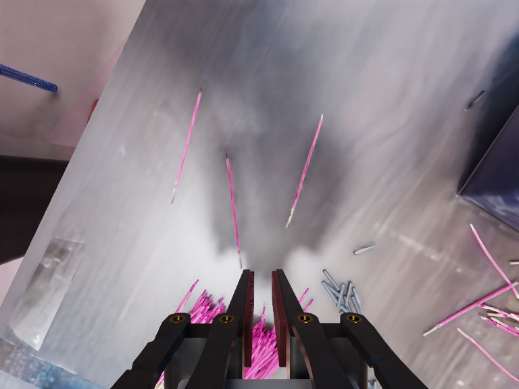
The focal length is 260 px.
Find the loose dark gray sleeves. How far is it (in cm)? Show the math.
Pixel: (359, 308)
Opposite edges: (334, 302), (356, 289)
Apparent size = sqrt((356 - 334)**2 + (302 - 289)**2) = 26 px
Real size ~ 2.1 cm
Distance = focal length * real size / apparent size = 260 * 2.1 / 26 = 21.0 cm
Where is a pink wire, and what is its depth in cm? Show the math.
Pixel: (240, 263)
Opposite edges: (227, 152), (241, 268)
Apparent size = sqrt((241 - 227)**2 + (268 - 152)**2) = 117 px
Real size ~ 9.3 cm
Distance = focal length * real size / apparent size = 260 * 9.3 / 117 = 20.7 cm
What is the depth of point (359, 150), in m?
0.210
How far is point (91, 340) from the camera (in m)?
0.213
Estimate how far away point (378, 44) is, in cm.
20.5
